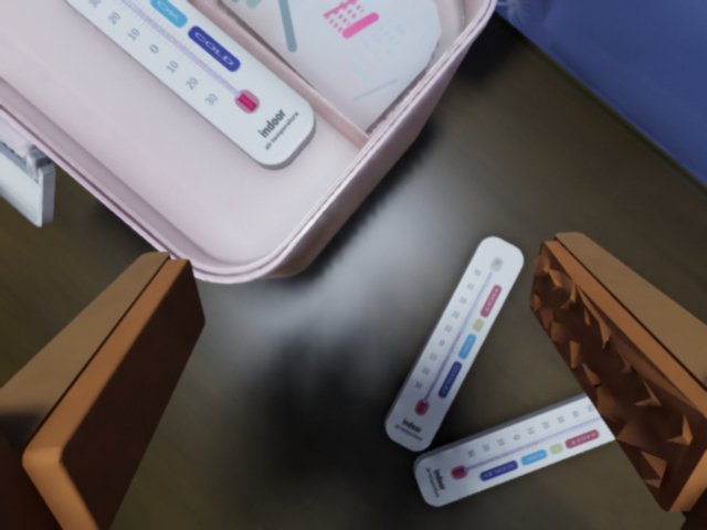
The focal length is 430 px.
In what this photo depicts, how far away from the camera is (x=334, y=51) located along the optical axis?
0.552ft

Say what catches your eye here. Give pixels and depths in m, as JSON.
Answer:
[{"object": "white thermometer", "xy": [447, 348], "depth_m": 0.272}, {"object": "pink medical kit", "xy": [229, 278], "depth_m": 0.149}]

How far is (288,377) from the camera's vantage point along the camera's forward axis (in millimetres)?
279

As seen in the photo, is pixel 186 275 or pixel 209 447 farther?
pixel 209 447

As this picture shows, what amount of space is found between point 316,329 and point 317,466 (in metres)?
0.086

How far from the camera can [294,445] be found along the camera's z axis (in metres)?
0.276

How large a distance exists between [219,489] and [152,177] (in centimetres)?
20.4

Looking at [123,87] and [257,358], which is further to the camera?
[257,358]

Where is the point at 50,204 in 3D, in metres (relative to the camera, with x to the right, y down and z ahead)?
(-0.121, -0.024, 0.173)

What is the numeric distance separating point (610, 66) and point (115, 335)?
0.319 m

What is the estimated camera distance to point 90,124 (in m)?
0.174

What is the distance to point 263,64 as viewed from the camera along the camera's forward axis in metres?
0.172

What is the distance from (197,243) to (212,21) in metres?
0.088

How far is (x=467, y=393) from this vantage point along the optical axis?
0.917 feet

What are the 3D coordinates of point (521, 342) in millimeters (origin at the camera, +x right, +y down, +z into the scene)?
(109, 50, 282)

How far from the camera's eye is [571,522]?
0.276 m

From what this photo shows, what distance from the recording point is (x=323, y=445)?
0.908ft

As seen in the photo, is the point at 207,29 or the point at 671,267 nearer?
the point at 207,29
